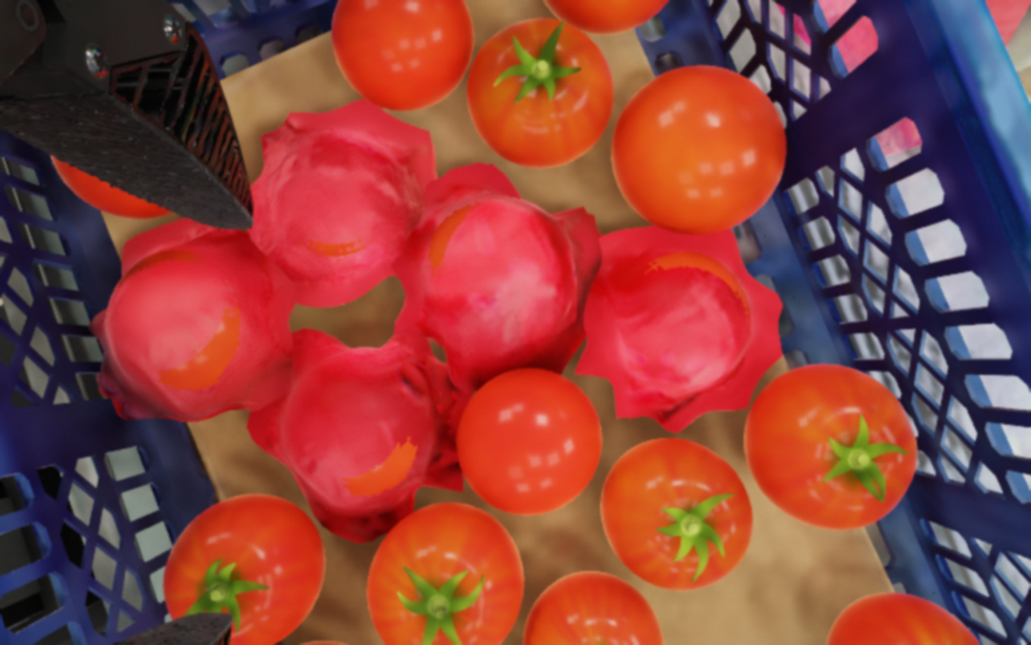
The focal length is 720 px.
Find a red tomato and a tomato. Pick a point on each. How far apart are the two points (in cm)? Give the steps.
Red tomato: pixel (651, 504), depth ~ 27.9 cm
Tomato: pixel (551, 92), depth ~ 28.7 cm
Offset in the image plane ~ 16.6 cm
Depth offset = 28.7 - 27.9 = 0.8 cm
Straight-line distance = sqrt(offset in the image plane**2 + depth offset**2) = sqrt(16.6**2 + 0.8**2) = 16.6 cm
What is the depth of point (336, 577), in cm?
33.3
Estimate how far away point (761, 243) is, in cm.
34.6
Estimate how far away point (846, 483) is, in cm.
27.6
